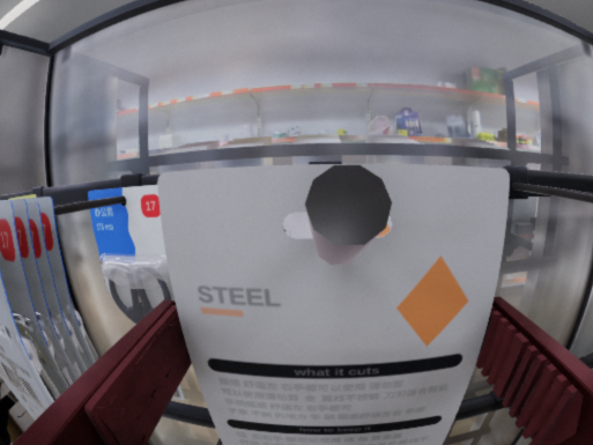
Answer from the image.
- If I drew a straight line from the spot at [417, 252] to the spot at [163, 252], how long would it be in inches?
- Around 7.9 inches.
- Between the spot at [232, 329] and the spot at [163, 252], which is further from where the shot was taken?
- The spot at [163, 252].
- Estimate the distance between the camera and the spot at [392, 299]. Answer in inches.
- Around 2.5 inches.
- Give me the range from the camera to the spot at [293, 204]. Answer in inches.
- Around 2.4 inches.
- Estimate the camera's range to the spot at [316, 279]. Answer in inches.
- Around 2.6 inches.
